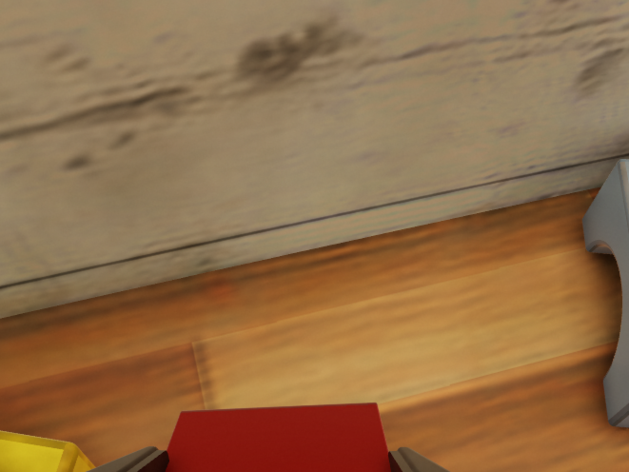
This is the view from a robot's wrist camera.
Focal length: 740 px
Estimate the real-world distance between the surface at (24, 343) and the surface at (59, 464). I need it in cm. Answer in JSON.
=> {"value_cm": 5.4}
Estimate the real-world distance between the surface at (275, 423) and the surface at (394, 374). I need it in cm. Answer in JSON.
=> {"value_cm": 8.9}
Estimate the real-world distance between the surface at (322, 255) and the surface at (35, 462). I need it in cm. Answer in JSON.
=> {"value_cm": 9.1}
Range to the surface at (24, 343) in cm? Answer in JSON.
=> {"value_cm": 18.8}
How far into the scene is the surface at (275, 423), counting from the camera in cm? Answer in JSON.
=> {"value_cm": 10.2}
What's the distance to the surface at (452, 221) from the camera position in cm? Answer in JSON.
=> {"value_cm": 21.1}
